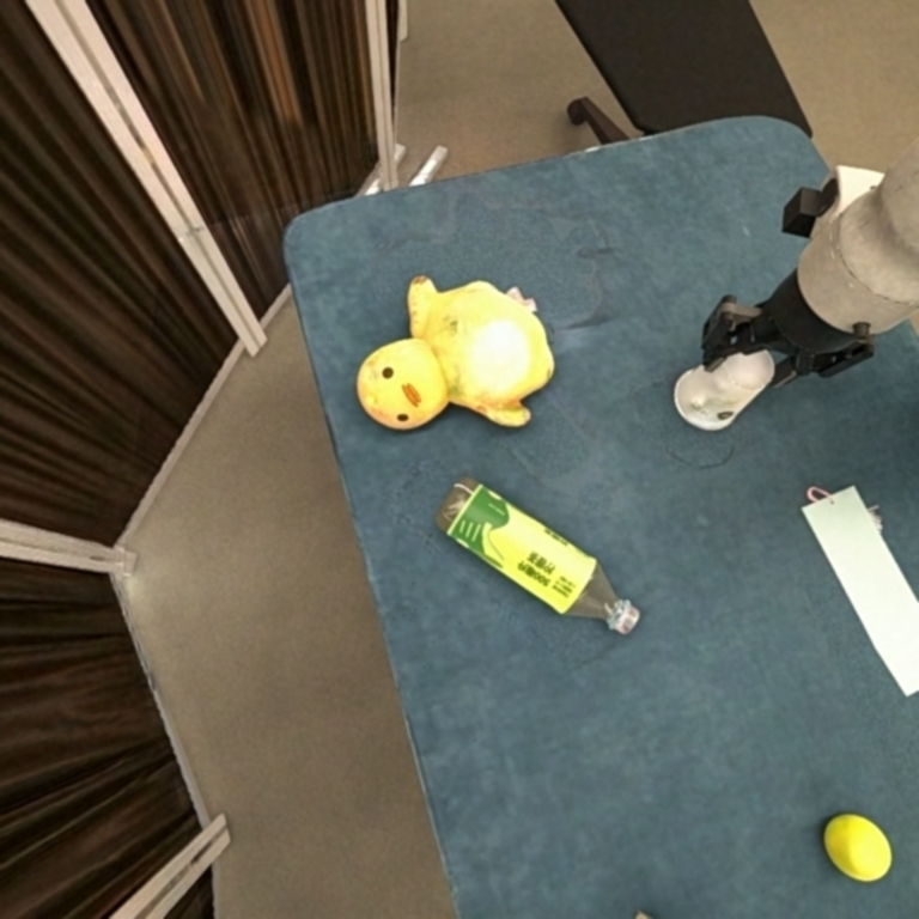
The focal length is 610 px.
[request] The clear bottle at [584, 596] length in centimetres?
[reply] Around 20.7 centimetres
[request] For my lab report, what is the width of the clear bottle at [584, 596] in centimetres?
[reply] Around 5.9 centimetres
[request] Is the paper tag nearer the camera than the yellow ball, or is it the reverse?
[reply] The yellow ball
